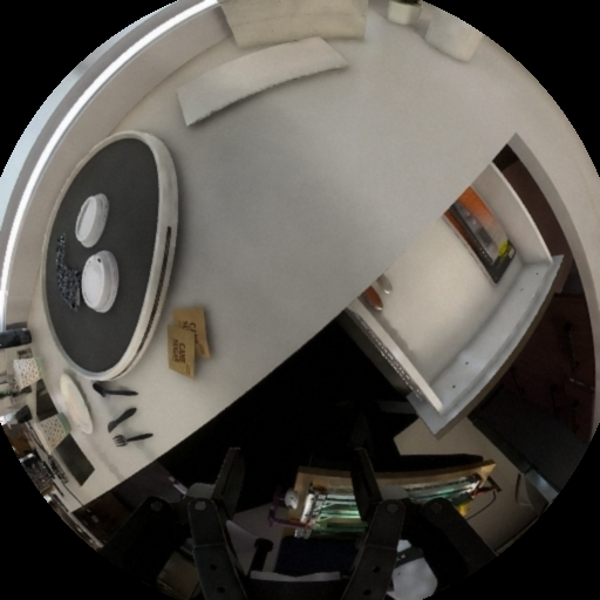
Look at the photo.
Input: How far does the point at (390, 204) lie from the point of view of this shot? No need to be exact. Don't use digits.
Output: Twenty-two centimetres.
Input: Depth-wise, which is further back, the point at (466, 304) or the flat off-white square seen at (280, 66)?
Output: The point at (466, 304).
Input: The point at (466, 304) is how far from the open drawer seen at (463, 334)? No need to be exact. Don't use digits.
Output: Six centimetres.
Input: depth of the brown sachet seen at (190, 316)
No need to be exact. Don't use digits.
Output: Twenty-four centimetres.
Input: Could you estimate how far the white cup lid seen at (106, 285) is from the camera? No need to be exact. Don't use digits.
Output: Twenty-two centimetres.
